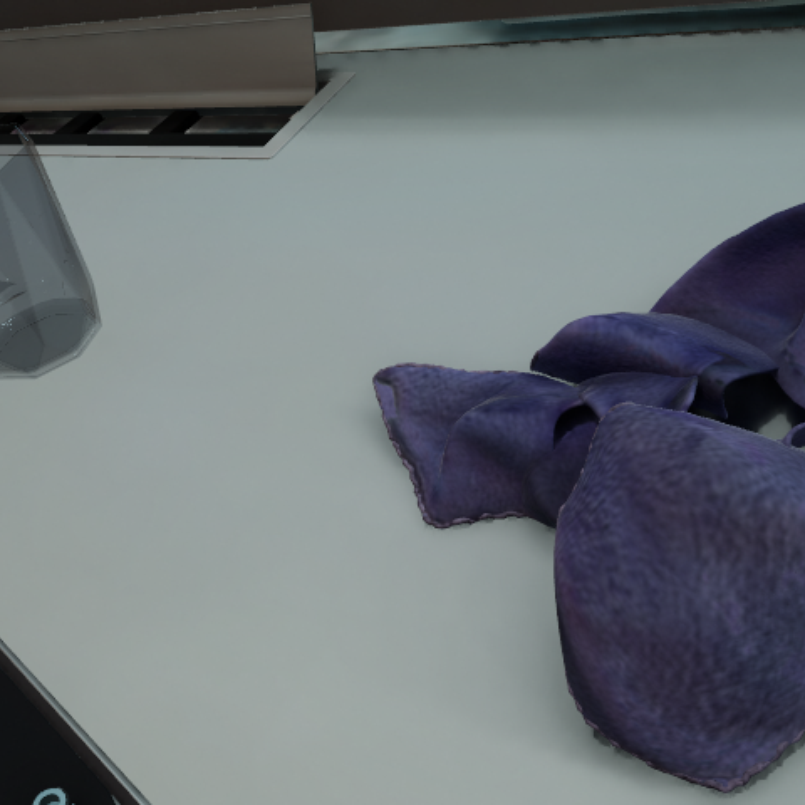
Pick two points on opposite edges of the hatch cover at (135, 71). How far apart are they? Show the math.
True span: about 6.5 cm
Opposite edges: (131, 18), (139, 108)
Apparent span = sqrt((139 - 131)^2 + (108 - 18)^2) = 90 px
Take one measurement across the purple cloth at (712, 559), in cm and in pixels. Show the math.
True span: about 14.7 cm
Opposite edges: (615, 313), (786, 747)
Apparent span = sqrt((786 - 615)^2 + (747 - 313)^2) = 466 px
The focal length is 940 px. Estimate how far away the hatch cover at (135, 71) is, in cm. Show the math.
Distance from the camera = focal length * true span / apparent span = 940 * 6.5 / 90 = 67.9 cm
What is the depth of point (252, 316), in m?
0.459
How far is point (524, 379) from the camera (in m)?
0.344
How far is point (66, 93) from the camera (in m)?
0.771
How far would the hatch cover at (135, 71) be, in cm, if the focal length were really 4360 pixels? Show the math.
Distance from the camera = focal length * true span / apparent span = 4360 * 6.5 / 90 = 314.9 cm
